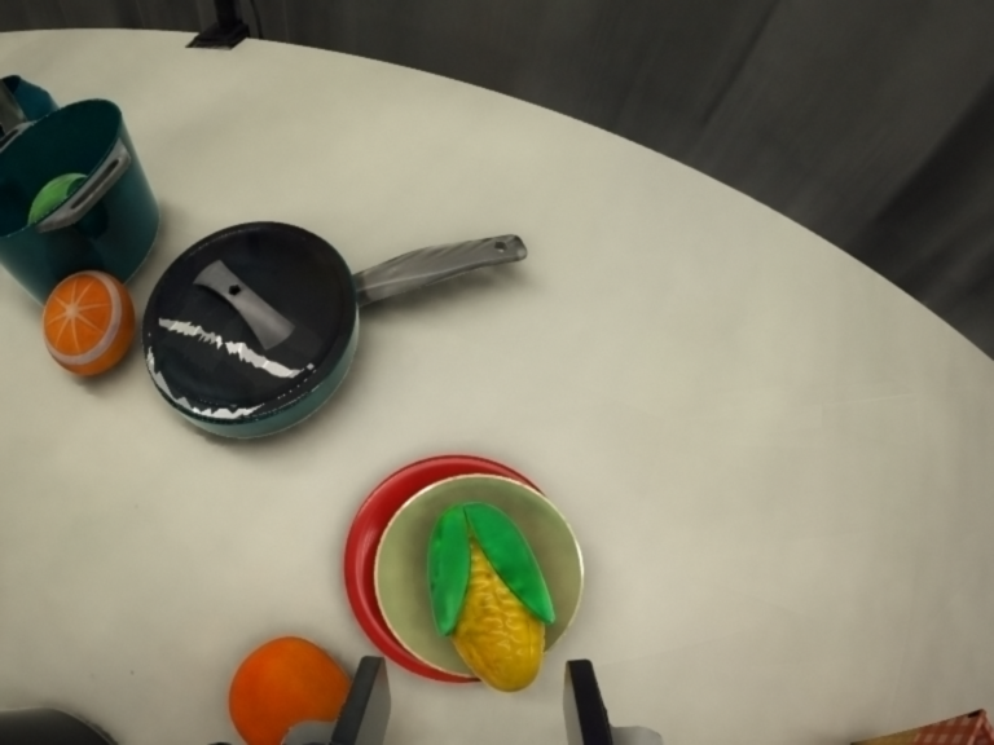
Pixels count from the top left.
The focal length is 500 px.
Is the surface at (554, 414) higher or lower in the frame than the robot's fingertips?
higher

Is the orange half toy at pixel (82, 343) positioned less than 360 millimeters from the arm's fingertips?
yes

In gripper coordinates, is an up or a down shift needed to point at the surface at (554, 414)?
up

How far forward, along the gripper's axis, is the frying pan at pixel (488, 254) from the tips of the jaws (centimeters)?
14.9

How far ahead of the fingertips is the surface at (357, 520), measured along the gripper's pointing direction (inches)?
3.3

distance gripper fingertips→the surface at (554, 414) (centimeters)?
15.0

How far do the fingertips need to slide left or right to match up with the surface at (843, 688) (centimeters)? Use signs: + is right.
21.3

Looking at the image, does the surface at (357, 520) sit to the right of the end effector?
no

